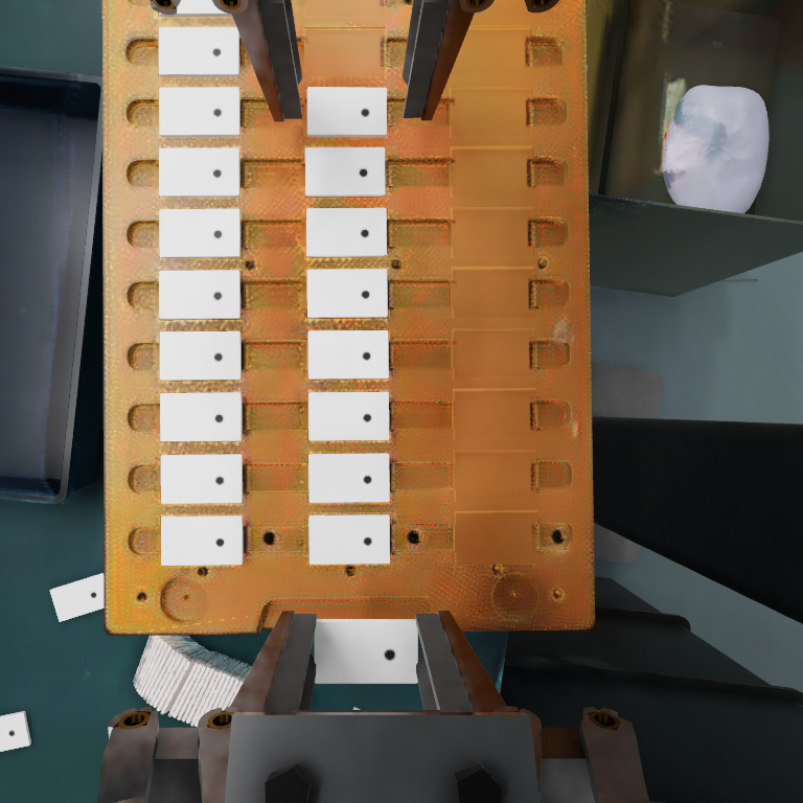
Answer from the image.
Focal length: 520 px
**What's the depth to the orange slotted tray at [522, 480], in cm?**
About 23.0 cm

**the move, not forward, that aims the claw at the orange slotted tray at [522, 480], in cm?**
Right: 6.9 cm; up: 4.7 cm

